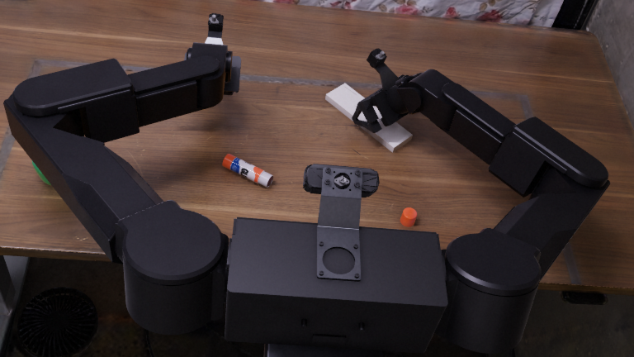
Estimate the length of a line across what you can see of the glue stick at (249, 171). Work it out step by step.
Actual size ~ 9.9 cm
Edges: (224, 158), (271, 182)
Apparent size = sqrt((271 - 224)**2 + (182 - 158)**2) = 53 px
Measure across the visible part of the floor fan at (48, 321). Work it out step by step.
Actual size ~ 21.1 cm
Edges: (18, 321), (98, 321)
Apparent size = 98 - 18 = 80 px
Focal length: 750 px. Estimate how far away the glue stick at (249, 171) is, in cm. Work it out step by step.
Distance from the camera = focal length * actual size / apparent size = 750 * 9.9 / 53 = 140.1 cm
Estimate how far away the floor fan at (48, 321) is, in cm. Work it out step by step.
Distance from the camera = focal length * actual size / apparent size = 750 * 21.1 / 80 = 197.8 cm
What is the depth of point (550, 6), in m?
1.815
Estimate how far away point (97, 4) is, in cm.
168.4
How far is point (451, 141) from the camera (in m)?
1.531
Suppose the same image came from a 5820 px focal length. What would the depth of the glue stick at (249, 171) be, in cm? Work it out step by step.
Distance from the camera = focal length * actual size / apparent size = 5820 * 9.9 / 53 = 1087.1 cm
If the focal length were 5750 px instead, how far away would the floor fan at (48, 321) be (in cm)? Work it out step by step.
Distance from the camera = focal length * actual size / apparent size = 5750 * 21.1 / 80 = 1516.6 cm
